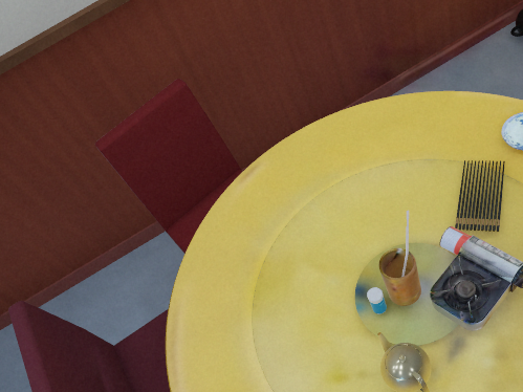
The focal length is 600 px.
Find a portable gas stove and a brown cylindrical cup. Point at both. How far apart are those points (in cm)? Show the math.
Portable gas stove: pixel (461, 283), depth ≈ 161.9 cm
Brown cylindrical cup: pixel (405, 286), depth ≈ 162.6 cm
Offset across the image ≈ 15.3 cm
Depth offset = 162.6 − 161.9 = 0.7 cm
Total distance = √(offset across the image² + depth offset²) = √(15.3² + 0.7²) = 15.3 cm
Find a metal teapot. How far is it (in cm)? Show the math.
Location: (412, 377)
Opposite edges: (380, 371), (430, 366)
Size in pixels = √((430 − 380)² + (371 − 366)²) = 50 px
Real size ≈ 12.9 cm
Depth = focal length × real size / size in pixels = 600 × 12.9 / 50 = 154.8 cm
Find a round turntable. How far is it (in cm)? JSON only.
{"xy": [331, 364], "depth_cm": 168.9}
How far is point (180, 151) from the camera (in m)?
2.377
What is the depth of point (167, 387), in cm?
215.3
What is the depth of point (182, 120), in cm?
231.7
